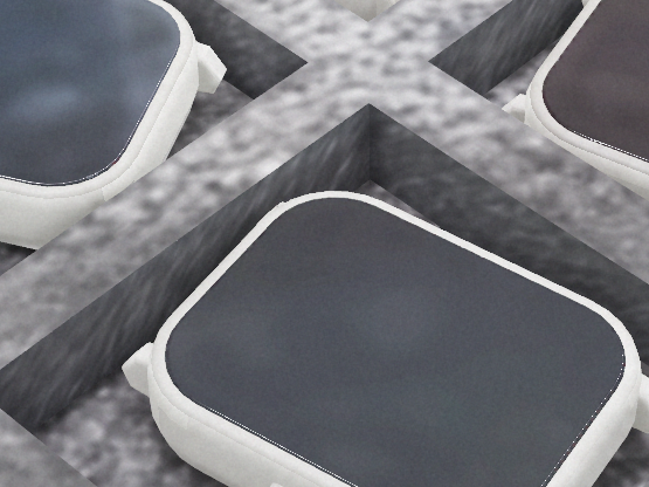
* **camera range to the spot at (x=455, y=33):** 26 centimeters
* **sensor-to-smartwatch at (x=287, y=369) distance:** 23 centimeters
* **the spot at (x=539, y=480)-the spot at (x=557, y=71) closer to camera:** the spot at (x=539, y=480)
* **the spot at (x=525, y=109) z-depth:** 26 centimeters
